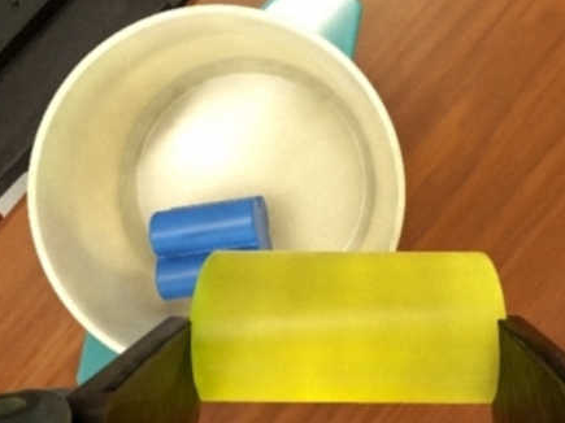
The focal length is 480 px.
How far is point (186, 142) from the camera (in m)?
0.216
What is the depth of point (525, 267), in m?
0.220
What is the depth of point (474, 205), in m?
0.220
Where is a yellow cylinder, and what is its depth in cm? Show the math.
Location: (404, 335)
Endpoints: (192, 325), (497, 327)
Span in pixels = sqrt((497 - 192)^2 + (327 - 325)^2) = 305 px
Real span ≈ 5.5 cm
Distance = focal length * real span / span in pixels = 480 * 5.5 / 305 = 8.7 cm
